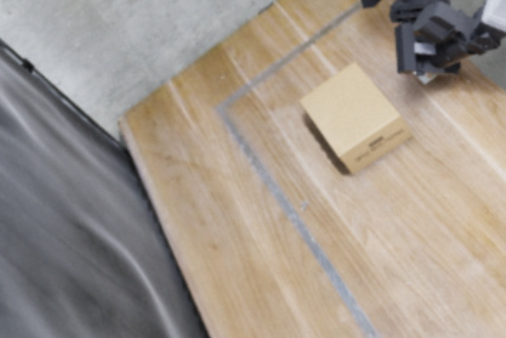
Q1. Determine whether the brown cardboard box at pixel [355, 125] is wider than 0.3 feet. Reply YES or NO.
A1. YES

